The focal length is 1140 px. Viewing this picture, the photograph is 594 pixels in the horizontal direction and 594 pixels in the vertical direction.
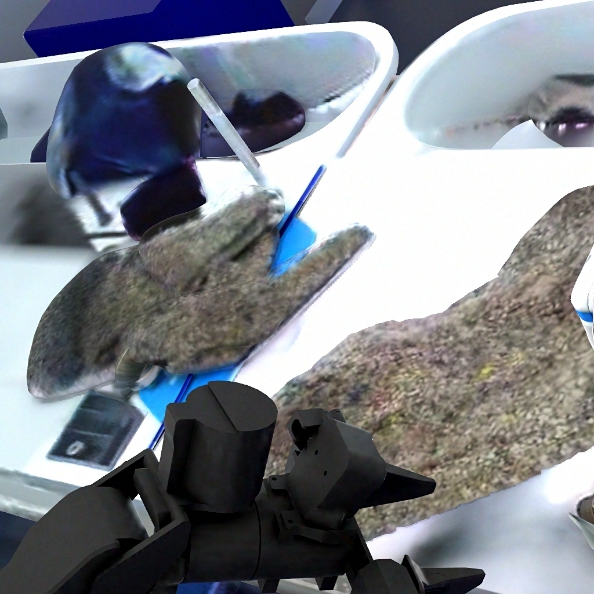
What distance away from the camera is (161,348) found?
1.306 m

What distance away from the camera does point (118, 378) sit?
4.377 feet

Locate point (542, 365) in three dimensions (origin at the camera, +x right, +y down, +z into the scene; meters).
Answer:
(0.231, 0.065, 1.072)

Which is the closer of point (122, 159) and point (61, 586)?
point (61, 586)

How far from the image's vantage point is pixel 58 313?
147.3cm

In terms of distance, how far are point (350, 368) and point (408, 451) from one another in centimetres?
14.3

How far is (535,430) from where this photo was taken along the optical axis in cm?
102.6

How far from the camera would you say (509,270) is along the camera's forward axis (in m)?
1.179

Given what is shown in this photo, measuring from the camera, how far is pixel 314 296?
4.262ft

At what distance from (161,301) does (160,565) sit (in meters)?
0.722

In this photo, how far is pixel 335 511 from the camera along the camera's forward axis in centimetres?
72.1

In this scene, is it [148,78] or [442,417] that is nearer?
[442,417]

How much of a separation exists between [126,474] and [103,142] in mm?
993

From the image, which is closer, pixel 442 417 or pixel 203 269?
pixel 442 417

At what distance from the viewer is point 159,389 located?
4.348 feet

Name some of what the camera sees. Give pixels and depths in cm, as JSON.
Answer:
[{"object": "long thin blue rod", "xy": [301, 199], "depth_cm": 143.7}, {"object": "tape roll", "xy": [152, 373], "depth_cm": 133.4}]

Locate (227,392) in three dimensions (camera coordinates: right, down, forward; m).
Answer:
(-0.043, 0.059, 0.707)

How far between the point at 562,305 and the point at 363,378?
0.215 meters
